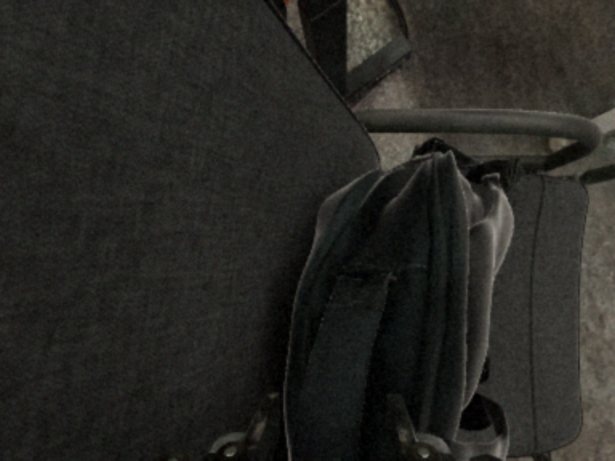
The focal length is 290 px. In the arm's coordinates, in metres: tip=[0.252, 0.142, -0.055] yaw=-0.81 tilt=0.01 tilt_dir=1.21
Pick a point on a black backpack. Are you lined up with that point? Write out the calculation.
Black backpack: at (385, 266)
Going straight down, the gripper lands at: (337, 383)
Gap right in the picture ≈ 0.027 m
Gap up in the picture ≈ 0.071 m
Picture right, in the arm's axes = (cos(yaw), sin(yaw)) = (cos(-0.81), sin(-0.81)) = (0.689, -0.724)
Picture up, in the arm's axes = (-sin(yaw), cos(yaw)) = (0.724, 0.689)
Move = gap right * picture right + gap up * picture up = 0.027 * (0.689, -0.724) + 0.071 * (0.724, 0.689) = (0.070, 0.029) m
Goal = tip + move = (0.252, 0.142) + (0.070, 0.029) = (0.322, 0.171) m
Distance to move = sqrt(0.070^2 + 0.029^2) = 0.076 m
Lined up (within 0.02 m)? 0.076 >= 0.02, so no
